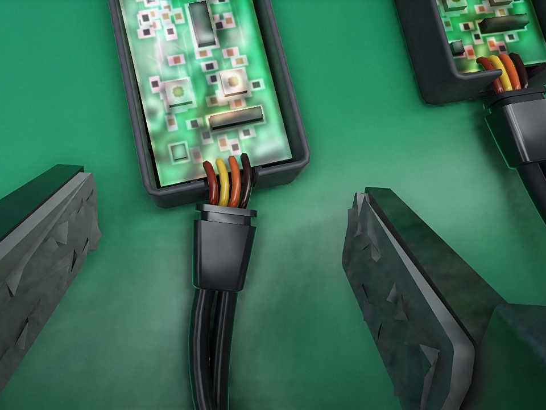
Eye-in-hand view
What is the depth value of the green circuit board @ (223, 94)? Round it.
9 centimeters
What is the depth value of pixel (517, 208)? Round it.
11 centimeters
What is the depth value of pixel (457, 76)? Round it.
10 centimeters
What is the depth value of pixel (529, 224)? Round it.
11 centimeters
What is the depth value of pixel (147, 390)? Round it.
9 centimeters
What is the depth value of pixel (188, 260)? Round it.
9 centimeters
